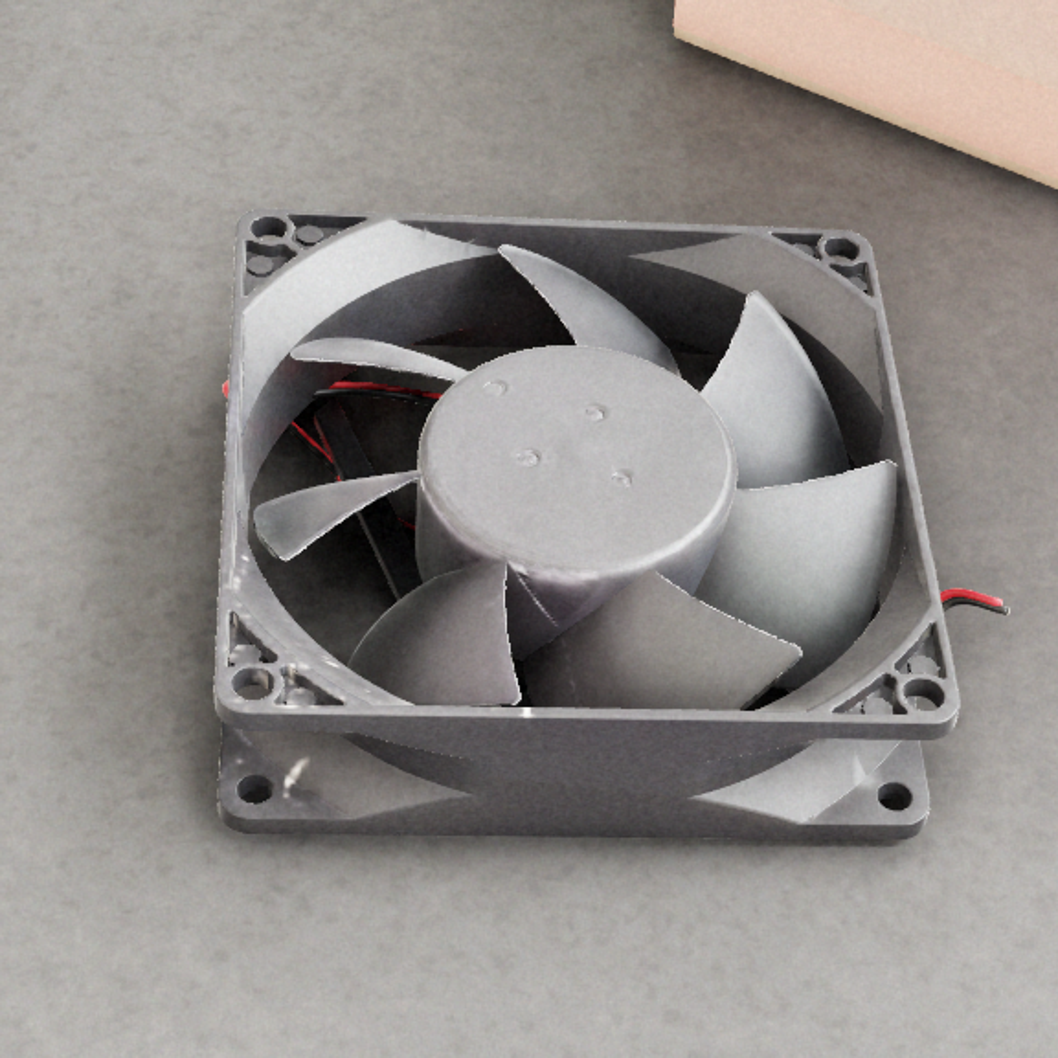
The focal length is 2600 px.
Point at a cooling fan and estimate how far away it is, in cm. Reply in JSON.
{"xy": [737, 562], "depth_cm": 34.6}
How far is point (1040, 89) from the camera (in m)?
0.418
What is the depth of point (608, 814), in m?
0.330
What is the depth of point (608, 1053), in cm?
31.5
